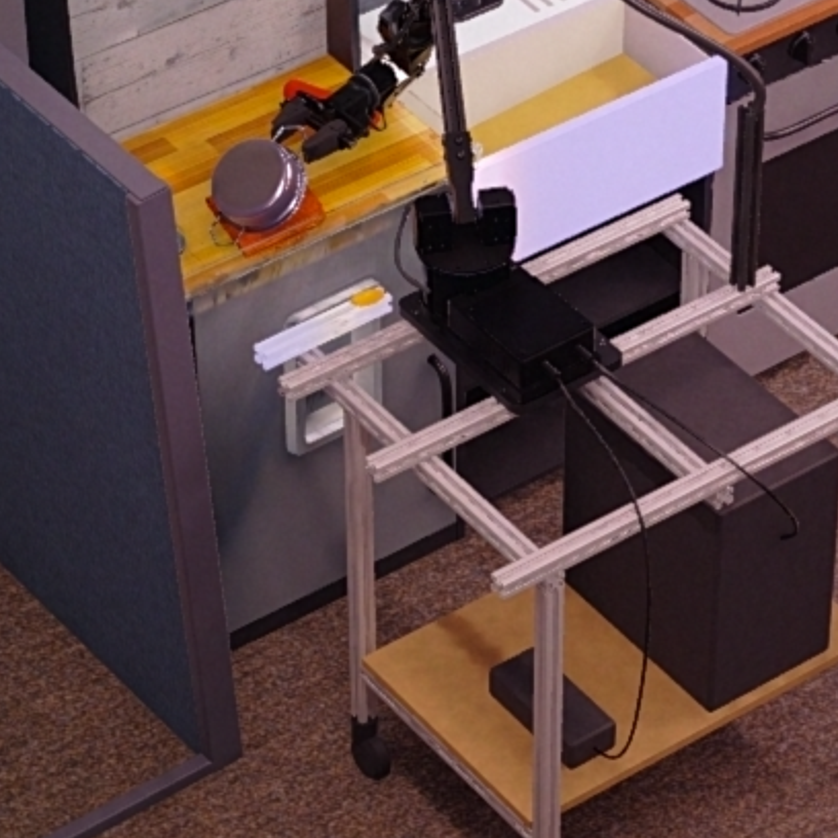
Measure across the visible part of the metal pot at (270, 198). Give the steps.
True size ~ 9.5 cm
Opposite edges: (257, 138), (257, 233)
Apparent size = 233 - 138 = 95 px
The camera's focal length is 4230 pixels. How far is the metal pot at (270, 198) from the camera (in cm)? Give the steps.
Distance from the camera = focal length * true size / apparent size = 4230 * 9.5 / 95 = 423.0 cm
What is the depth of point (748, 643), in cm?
421.0
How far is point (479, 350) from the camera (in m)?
4.05
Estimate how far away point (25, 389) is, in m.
4.31
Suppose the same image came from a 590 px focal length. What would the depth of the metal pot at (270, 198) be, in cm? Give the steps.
Distance from the camera = focal length * true size / apparent size = 590 * 9.5 / 95 = 59.0 cm
